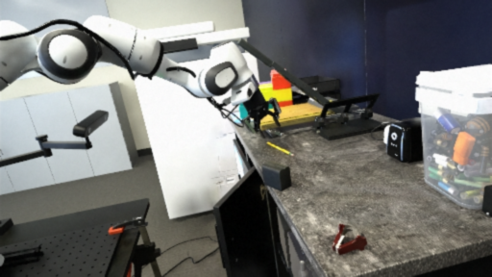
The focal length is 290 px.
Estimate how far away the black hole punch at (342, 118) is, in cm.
114.5
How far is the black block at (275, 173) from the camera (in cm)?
75.0
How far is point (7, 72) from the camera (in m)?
0.597
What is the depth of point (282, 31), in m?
2.357
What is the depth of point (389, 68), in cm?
115.9
